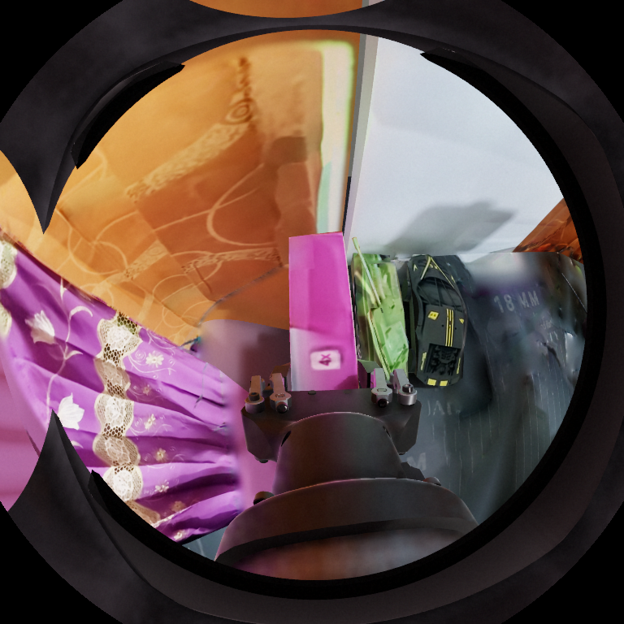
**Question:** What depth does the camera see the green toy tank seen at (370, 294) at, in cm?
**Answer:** 30.9cm

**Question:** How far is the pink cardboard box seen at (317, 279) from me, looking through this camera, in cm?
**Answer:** 22.0cm

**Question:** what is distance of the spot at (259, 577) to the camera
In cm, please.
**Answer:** 0.9cm

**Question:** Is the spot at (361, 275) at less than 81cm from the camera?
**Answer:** Yep

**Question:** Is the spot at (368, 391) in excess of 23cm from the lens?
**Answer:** Nope

